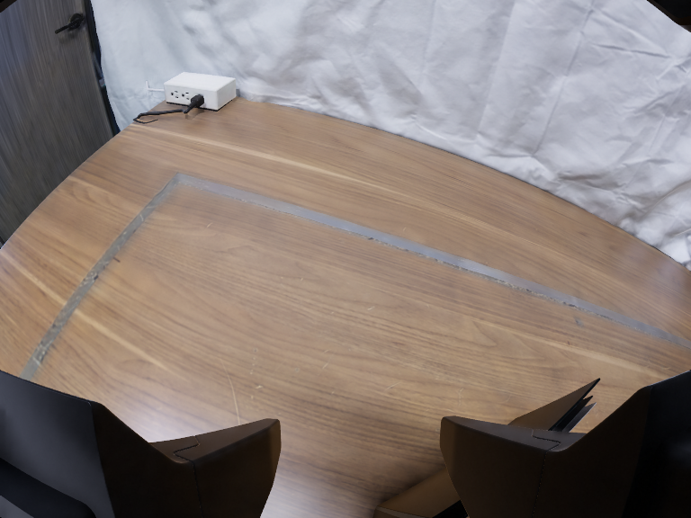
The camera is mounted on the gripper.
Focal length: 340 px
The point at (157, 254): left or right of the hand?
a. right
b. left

b. left

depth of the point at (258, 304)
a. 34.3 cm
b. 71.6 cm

a. 34.3 cm

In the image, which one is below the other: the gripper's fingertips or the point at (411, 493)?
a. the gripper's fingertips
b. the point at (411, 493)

b. the point at (411, 493)

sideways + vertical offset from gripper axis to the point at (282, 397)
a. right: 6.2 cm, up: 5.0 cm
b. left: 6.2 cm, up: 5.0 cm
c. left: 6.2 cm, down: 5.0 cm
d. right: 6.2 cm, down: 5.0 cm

c. left: 6.2 cm, down: 5.0 cm

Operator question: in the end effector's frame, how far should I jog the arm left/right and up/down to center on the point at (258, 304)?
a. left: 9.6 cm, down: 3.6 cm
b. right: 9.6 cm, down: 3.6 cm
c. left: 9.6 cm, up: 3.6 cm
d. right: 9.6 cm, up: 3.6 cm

c. left: 9.6 cm, up: 3.6 cm

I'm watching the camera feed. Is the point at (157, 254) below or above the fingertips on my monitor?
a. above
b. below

a. above

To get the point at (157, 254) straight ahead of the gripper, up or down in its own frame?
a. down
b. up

b. up

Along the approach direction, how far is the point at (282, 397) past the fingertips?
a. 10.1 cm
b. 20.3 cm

b. 20.3 cm

